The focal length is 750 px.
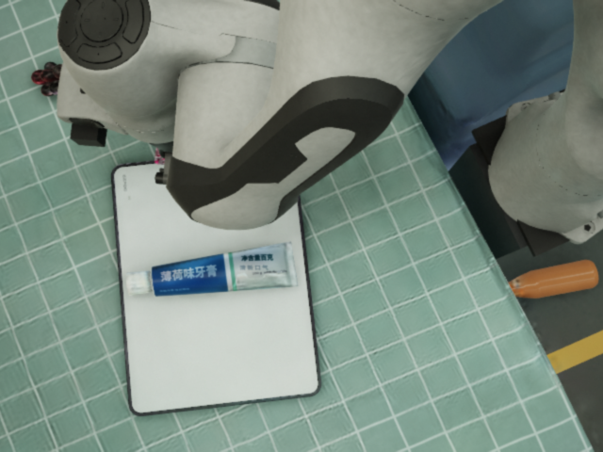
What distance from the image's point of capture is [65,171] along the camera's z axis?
92.0 cm

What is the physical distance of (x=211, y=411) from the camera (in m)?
0.876

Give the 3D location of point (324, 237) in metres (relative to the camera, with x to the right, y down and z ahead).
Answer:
(0.028, 0.014, 0.904)

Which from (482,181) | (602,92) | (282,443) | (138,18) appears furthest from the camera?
(482,181)

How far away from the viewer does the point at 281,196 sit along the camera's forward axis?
523 millimetres

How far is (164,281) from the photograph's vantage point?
859mm

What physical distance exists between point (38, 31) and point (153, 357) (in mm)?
434

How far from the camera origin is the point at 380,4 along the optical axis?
1.134 ft

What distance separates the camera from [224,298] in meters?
0.888

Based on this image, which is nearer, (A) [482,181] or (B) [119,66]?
(B) [119,66]

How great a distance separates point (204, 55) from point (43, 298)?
1.578 ft

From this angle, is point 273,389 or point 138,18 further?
point 273,389

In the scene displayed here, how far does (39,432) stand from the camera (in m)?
0.875

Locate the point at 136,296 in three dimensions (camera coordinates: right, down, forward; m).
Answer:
(-0.196, 0.083, 0.890)

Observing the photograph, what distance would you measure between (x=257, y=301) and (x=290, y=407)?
0.129 meters

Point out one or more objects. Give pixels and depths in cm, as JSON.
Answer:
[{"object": "orange bottle", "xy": [541, 287], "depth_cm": 156.0}]

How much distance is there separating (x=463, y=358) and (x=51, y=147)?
560 mm

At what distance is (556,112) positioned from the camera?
711 mm
